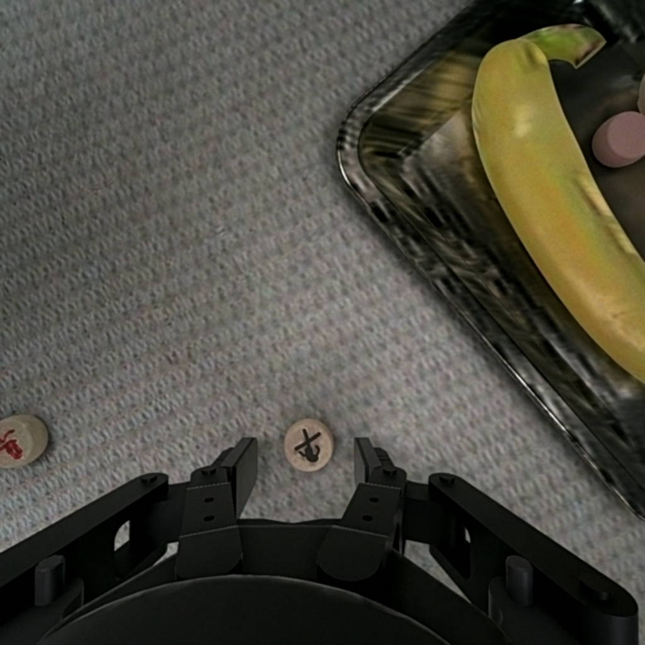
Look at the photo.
1. Is point (469,301) at less than 6.7 centimeters from the camera?
no
2. How far is point (603,170) from where the picture was taken?
roughly 17.2 centimeters
3. depth from camera for point (616,154)
roughly 16.1 centimeters
4. What's the distance between point (616,154) and point (429,182)?
roughly 9.0 centimeters
5. In the actual world, point (603,170) is how far from the yellow banana seen at (559,220)?
roughly 6.6 centimeters
6. What's the distance to the yellow banana seen at (559,220) from the camera position?
roughly 14.1 centimeters
